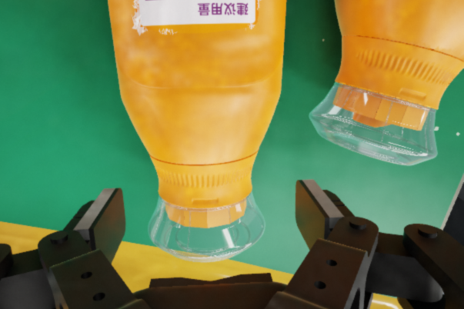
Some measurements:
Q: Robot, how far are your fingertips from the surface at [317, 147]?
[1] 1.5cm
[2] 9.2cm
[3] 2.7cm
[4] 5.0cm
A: [2]
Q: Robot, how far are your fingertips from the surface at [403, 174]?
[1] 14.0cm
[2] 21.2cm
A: [1]
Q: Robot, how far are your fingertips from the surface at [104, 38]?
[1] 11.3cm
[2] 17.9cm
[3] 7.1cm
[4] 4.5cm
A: [1]
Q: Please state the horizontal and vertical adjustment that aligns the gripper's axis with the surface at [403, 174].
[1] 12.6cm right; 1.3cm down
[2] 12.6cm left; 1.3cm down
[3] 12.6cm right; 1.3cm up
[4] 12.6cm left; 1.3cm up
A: [1]
